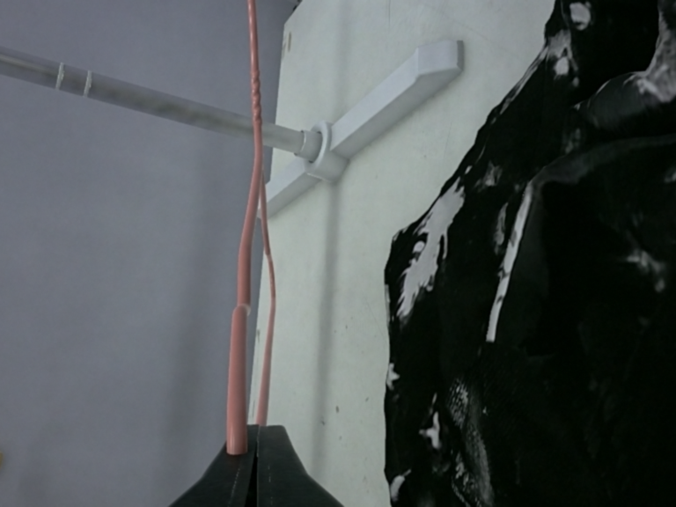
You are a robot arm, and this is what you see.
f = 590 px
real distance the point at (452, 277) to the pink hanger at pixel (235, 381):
24.7 cm.
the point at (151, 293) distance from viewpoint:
70.2 cm.
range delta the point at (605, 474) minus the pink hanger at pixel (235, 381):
11.3 cm.
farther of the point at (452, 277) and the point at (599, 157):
The point at (452, 277).
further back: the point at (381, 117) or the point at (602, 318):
The point at (381, 117).
